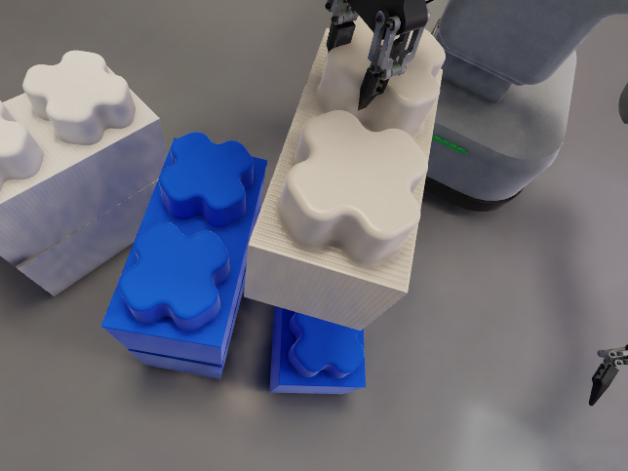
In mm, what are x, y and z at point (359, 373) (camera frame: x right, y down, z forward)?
(79, 240, 685)

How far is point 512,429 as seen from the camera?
0.844 meters

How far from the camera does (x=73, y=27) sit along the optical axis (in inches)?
42.99

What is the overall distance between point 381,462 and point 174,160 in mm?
667

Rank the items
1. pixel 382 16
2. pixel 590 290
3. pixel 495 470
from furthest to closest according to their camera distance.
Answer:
pixel 590 290 > pixel 495 470 > pixel 382 16

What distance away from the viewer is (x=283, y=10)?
128.6 centimetres

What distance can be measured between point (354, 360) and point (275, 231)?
35.9cm

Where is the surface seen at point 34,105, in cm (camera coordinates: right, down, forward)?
(-39.8, -18.3, 59.3)

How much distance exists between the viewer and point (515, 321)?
96.2cm

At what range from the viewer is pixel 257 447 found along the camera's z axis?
0.739 m

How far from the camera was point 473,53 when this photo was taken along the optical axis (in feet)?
2.227

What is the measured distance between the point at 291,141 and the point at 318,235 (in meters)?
0.119

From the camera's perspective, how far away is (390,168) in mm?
351

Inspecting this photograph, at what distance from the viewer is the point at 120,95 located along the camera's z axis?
0.599m

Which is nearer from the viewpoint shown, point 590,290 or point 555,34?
point 555,34

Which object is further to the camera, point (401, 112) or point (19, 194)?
point (19, 194)

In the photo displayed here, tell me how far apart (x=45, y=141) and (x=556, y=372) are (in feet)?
3.635
